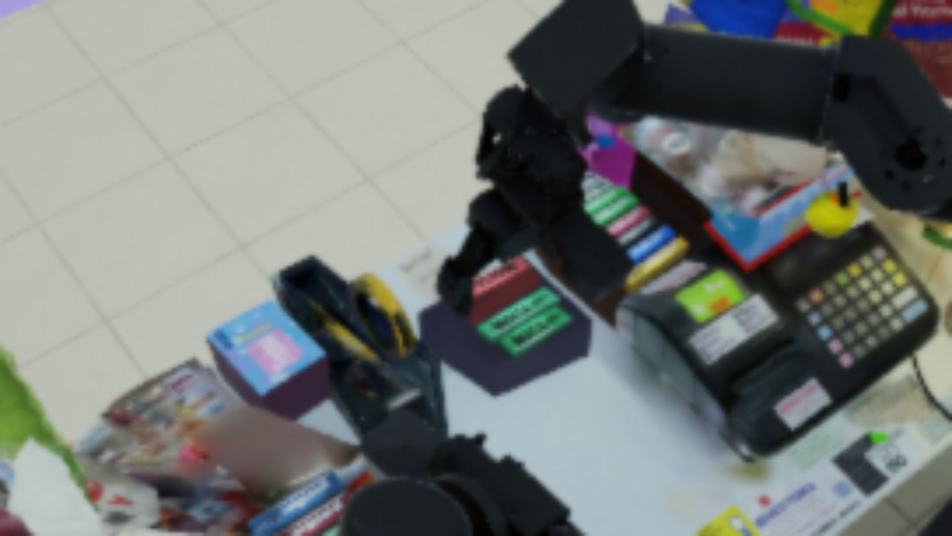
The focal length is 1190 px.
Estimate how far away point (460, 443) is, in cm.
75.8
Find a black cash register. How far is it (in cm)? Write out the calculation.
Position in the image: (701, 341)
Endpoints: (678, 395), (887, 238)
Apparent size = sqrt((887 - 678)^2 + (395 - 238)^2) = 261 px
Real size: about 27.8 cm
Depth = focal length * real size / apparent size = 1190 * 27.8 / 261 = 126.8 cm
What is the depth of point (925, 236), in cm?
136.1
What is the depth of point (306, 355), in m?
1.175
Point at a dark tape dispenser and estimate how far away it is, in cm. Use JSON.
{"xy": [362, 327], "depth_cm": 122.6}
